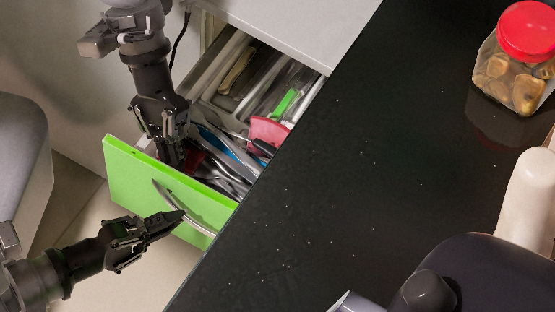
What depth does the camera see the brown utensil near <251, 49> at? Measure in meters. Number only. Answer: 2.77
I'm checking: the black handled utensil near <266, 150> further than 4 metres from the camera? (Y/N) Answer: N
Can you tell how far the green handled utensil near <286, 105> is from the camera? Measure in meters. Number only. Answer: 2.73
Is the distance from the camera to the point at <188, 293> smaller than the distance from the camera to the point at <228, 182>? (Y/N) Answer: Y
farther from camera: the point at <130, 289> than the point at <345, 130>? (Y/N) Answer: Y
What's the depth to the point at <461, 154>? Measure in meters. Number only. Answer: 2.39
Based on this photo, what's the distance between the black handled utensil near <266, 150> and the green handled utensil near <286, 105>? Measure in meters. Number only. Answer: 0.11
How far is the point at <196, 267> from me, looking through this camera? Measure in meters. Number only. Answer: 2.29
